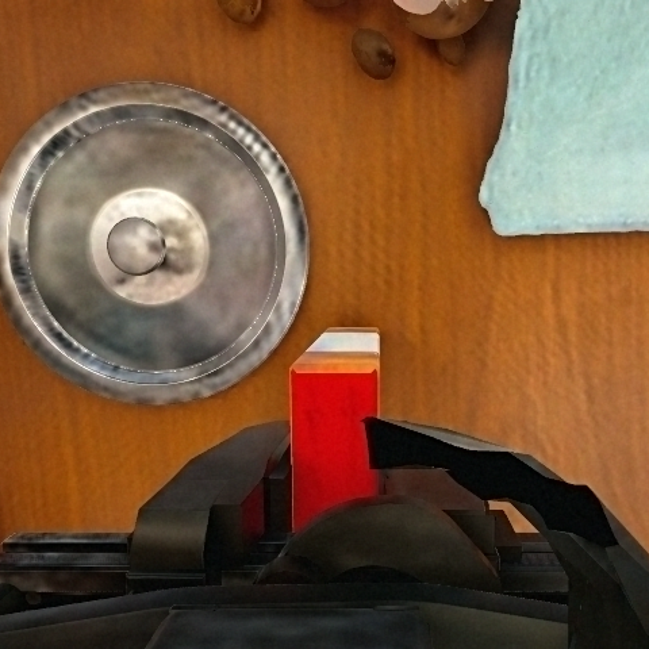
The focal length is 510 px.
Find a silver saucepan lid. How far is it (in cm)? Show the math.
Pixel: (125, 188)
Endpoints: (148, 81), (148, 405)
Size in pixels = 405 - 81 = 324 px
True size: about 10.1 cm
Depth = focal length * true size / size in pixels = 510 * 10.1 / 324 = 15.9 cm
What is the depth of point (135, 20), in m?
0.16
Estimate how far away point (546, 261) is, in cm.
16.6
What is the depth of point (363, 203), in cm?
16.4
